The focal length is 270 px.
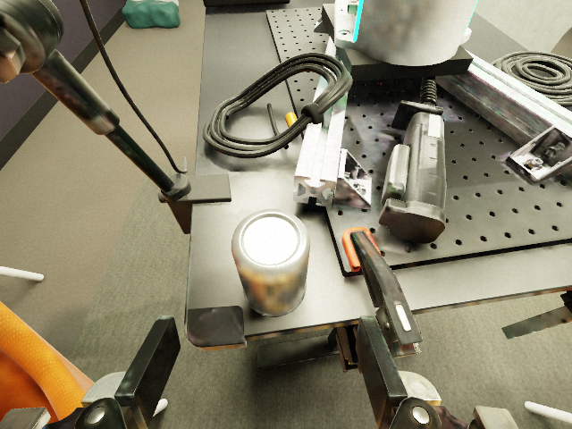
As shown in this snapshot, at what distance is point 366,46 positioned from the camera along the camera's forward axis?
34.8cm

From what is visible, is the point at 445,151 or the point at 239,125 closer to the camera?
the point at 445,151

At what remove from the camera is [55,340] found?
106.4 centimetres

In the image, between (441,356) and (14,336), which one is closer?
(14,336)

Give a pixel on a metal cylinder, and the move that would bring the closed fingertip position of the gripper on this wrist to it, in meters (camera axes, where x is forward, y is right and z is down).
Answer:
(276, 278), offset (0.026, 0.003, -0.010)

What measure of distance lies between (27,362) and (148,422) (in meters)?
0.471

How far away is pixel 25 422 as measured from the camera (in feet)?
0.259

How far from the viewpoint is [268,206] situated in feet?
0.979

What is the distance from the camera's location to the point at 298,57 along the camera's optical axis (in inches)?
13.49

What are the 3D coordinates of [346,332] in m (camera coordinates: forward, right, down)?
(0.280, 0.062, 0.121)

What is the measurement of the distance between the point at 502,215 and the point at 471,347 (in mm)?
1050

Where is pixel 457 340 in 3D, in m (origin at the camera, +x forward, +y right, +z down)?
(1.061, 0.667, 0.493)

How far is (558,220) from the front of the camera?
0.895ft

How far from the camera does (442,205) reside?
0.235 metres

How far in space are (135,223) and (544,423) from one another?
1.813 m

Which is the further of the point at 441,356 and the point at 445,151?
the point at 441,356

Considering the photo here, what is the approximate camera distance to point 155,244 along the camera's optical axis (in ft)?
4.278

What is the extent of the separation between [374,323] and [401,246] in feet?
0.503
